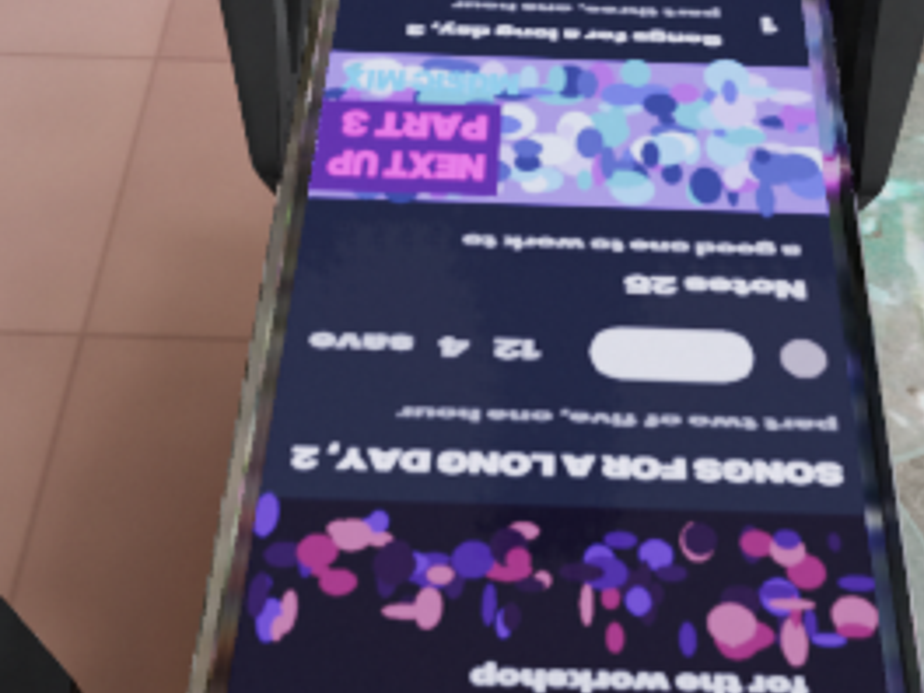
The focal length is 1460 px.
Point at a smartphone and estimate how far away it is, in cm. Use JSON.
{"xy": [547, 246], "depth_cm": 17.7}
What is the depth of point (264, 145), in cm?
17.9
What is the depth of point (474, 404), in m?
0.16
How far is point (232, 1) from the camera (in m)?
0.17
